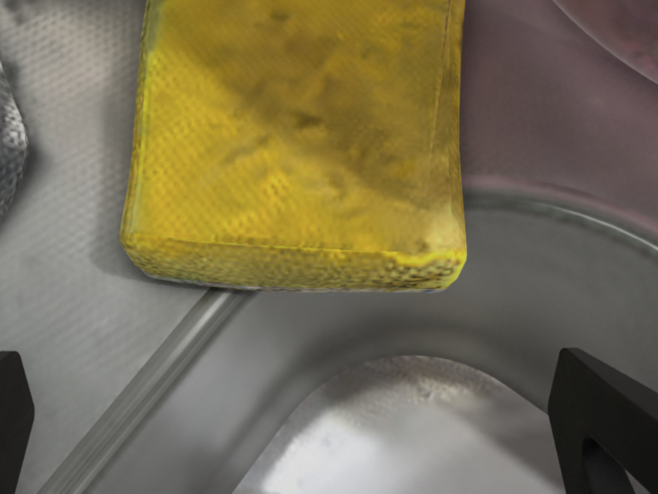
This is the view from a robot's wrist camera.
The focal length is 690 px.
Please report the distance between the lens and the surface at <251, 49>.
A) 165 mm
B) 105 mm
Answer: A)
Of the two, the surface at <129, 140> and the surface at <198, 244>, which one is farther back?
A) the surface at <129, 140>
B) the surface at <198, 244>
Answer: A)
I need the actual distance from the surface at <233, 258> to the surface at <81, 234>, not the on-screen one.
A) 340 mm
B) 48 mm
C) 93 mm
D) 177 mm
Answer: B)
